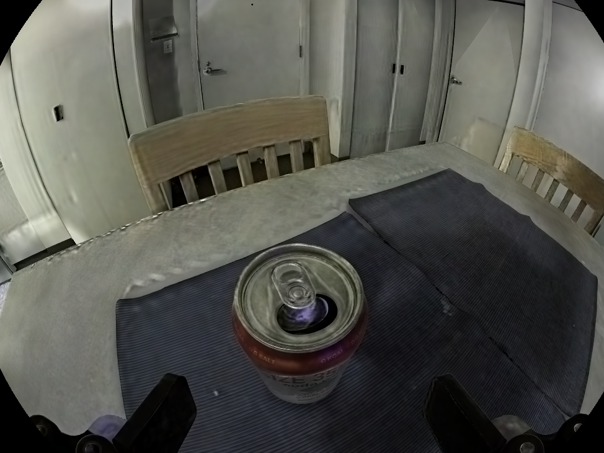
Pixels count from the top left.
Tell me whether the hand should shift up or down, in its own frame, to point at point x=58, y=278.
In gripper coordinates, pointing straight at point x=58, y=278 requires the gripper to move down.
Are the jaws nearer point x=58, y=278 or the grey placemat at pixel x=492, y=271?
The grey placemat at pixel x=492, y=271 is the closer one.
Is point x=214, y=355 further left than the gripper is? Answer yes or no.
Yes.
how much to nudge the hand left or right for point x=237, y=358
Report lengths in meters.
From here, 0.062 metres to the left.
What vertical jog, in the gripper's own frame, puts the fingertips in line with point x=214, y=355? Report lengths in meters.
The up/down offset of point x=214, y=355 from the tool axis, in the gripper's frame, is 0.064 metres down.
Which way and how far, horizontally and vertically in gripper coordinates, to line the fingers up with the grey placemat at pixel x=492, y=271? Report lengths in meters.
Shift 0.248 metres to the right and 0.018 metres down.
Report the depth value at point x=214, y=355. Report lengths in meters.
I'd say 0.173 metres.
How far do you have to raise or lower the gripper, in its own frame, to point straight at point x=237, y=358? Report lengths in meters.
In the end effector's frame, the vertical correction needed to align with point x=237, y=358 is 0.064 metres down.
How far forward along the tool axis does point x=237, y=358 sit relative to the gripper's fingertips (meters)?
0.096 metres along the approach axis.
